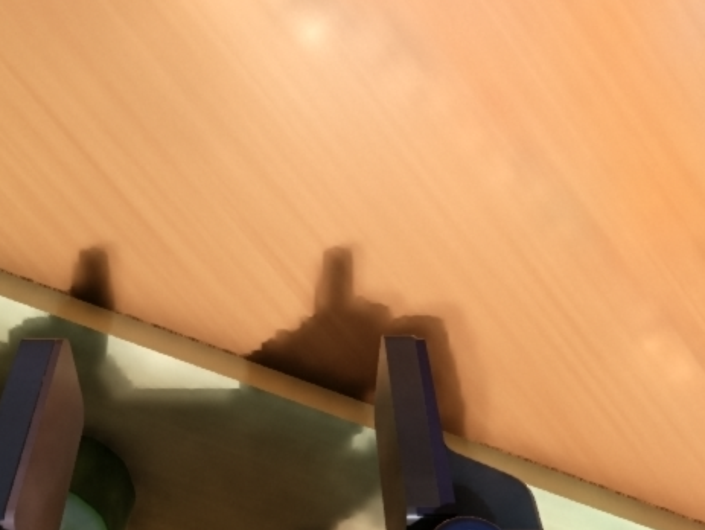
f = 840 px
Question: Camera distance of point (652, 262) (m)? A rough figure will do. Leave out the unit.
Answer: 0.22

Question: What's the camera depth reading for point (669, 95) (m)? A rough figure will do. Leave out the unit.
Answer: 0.21

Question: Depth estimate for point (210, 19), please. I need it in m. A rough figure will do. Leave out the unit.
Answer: 0.20

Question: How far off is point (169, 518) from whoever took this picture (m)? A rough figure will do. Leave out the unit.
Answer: 0.21

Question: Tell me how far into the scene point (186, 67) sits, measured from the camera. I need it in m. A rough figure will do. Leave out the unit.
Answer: 0.20

